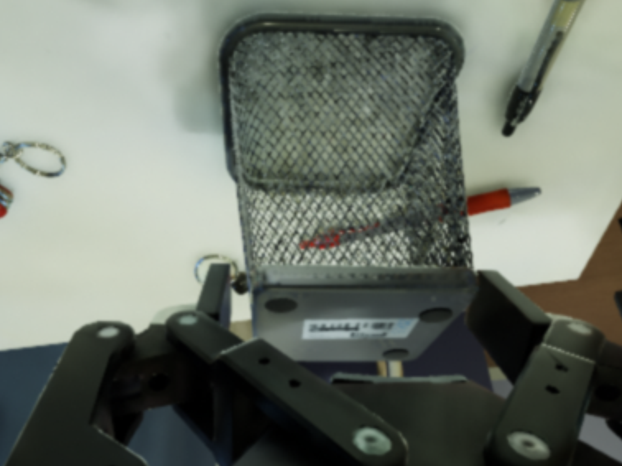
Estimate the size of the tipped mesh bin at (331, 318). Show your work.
True size ≈ 13.0 cm
Edges: (339, 15), (359, 360)
Size in pixels = √((359 - 339)² + (360 - 15)²) = 346 px
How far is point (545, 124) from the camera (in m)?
0.214
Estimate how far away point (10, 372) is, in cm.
71.6
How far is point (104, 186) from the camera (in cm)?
25.8
